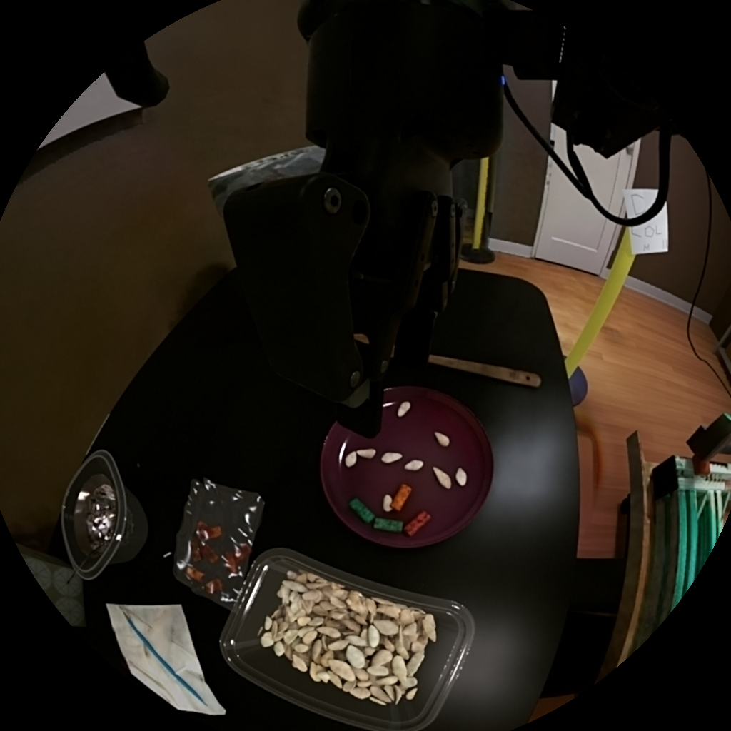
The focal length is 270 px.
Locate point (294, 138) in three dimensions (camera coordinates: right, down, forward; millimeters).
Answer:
(-276, -882, 769)

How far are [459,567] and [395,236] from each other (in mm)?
286

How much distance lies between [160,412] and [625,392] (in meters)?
1.880

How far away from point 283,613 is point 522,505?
272mm

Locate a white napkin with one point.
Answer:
(178, 607)

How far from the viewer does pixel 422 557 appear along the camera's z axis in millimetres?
219

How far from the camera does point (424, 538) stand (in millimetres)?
222

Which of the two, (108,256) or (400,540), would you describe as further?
(108,256)

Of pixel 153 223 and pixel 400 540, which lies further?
pixel 153 223

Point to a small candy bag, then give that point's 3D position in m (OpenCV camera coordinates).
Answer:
(218, 532), at (-0.160, 0.181, 0.224)

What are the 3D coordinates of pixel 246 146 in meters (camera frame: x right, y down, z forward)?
(-0.363, -0.669, 0.581)

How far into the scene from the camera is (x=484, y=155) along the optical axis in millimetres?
74

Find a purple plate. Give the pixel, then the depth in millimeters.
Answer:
(420, 438), 303 millimeters

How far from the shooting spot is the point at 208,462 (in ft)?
1.010

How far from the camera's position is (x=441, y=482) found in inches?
10.31

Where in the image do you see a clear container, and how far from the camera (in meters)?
(131, 515), 0.209 meters

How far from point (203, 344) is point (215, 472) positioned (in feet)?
0.927

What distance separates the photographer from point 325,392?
0.073 m

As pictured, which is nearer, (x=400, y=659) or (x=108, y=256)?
(x=400, y=659)

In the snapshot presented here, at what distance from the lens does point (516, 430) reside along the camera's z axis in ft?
0.965

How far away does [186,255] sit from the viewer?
530mm

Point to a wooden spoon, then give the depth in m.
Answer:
[515, 376], 0.338 m
